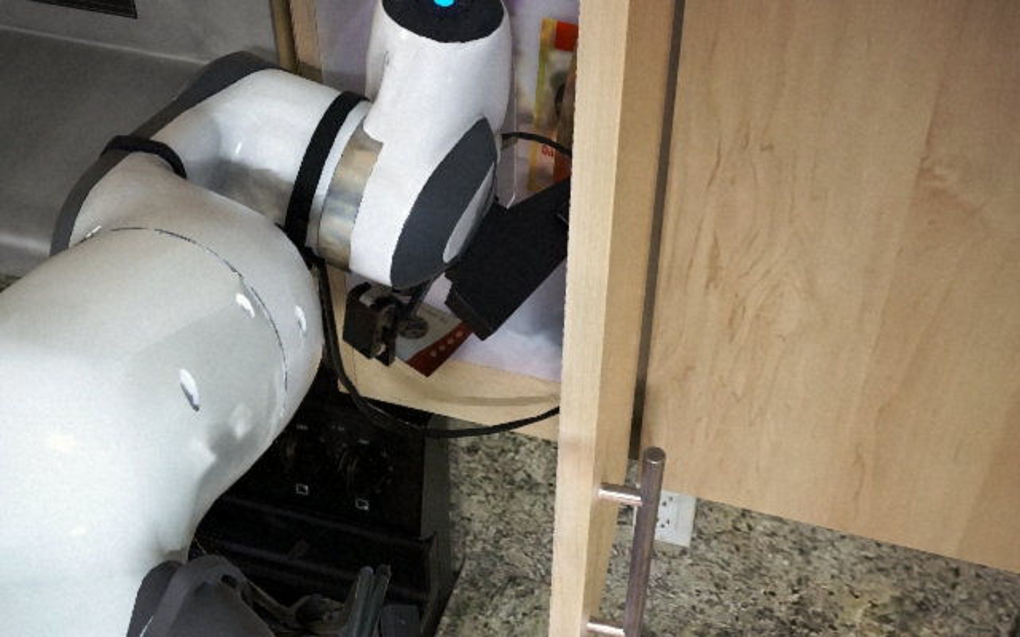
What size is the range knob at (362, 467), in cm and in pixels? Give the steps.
Actual span ≈ 5.1 cm
Opposite edges: (356, 447), (369, 490)
Apparent span = √((369 − 356)² + (490 − 447)²) = 45 px
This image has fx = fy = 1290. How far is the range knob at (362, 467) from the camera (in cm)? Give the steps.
Depth = focal length × actual span ÷ apparent span = 1290 × 5.1 ÷ 45 = 146.2 cm
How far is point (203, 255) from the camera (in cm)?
48.3
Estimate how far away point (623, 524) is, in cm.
151.9
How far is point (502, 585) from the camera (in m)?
1.642
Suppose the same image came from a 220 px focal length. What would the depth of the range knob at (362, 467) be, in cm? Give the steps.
Depth = focal length × actual span ÷ apparent span = 220 × 5.1 ÷ 45 = 24.9 cm
